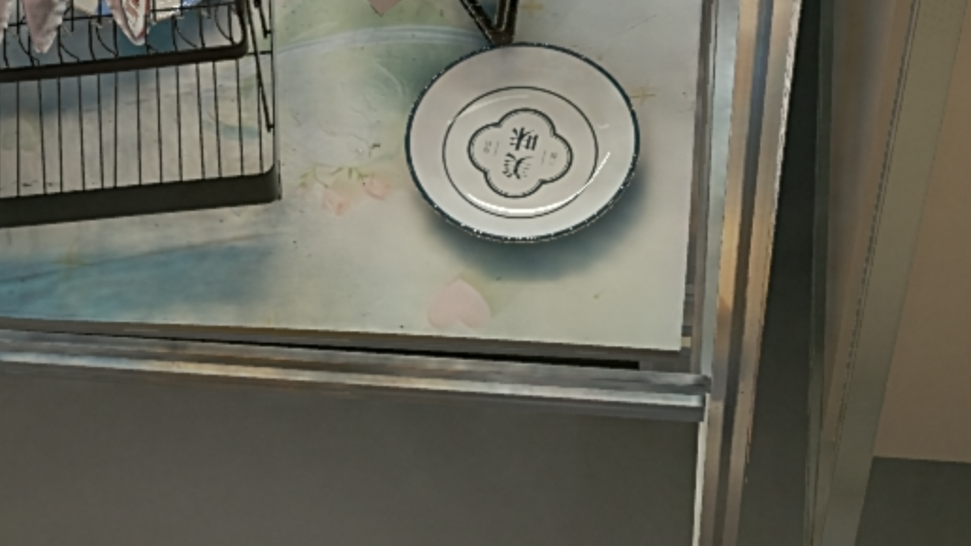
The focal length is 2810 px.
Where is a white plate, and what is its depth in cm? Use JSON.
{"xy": [490, 162], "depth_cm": 240.0}
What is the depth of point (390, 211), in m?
2.390
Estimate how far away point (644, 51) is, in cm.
245.1
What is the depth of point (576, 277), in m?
2.346
